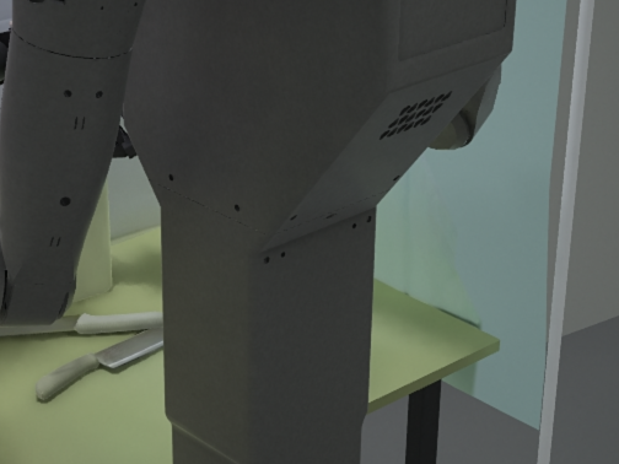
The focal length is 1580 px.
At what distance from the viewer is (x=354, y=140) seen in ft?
4.801

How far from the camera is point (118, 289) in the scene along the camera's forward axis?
2444mm

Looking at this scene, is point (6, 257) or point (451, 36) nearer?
point (451, 36)

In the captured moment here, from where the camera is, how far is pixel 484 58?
1.483m

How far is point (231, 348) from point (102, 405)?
513 mm

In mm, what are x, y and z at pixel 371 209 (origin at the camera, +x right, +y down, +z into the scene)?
(67, -25, 1708)

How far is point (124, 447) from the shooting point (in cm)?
204.3

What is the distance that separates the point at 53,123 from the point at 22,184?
7.6 cm

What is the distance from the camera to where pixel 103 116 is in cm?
147.0

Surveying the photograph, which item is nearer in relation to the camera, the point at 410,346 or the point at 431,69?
the point at 431,69

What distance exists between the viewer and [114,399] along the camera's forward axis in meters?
2.149

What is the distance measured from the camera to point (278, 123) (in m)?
1.513

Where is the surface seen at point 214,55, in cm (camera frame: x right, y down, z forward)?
(-9.4, -17.3, 155.4)

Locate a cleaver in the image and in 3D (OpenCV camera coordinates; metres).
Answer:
(134, 351), at (-0.250, 0.171, 2.254)

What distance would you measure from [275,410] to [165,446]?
384mm

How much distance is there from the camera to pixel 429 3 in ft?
4.611

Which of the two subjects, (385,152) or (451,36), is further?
(385,152)

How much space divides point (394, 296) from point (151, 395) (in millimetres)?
463
